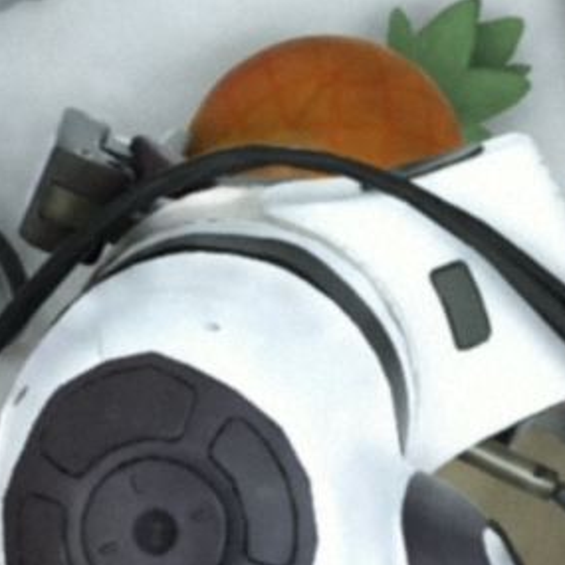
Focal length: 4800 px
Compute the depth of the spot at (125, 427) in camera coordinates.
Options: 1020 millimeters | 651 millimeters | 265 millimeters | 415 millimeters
1020 millimeters
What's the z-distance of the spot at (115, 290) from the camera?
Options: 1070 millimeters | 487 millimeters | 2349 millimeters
1070 millimeters
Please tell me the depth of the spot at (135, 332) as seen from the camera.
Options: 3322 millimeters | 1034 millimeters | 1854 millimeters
1034 millimeters
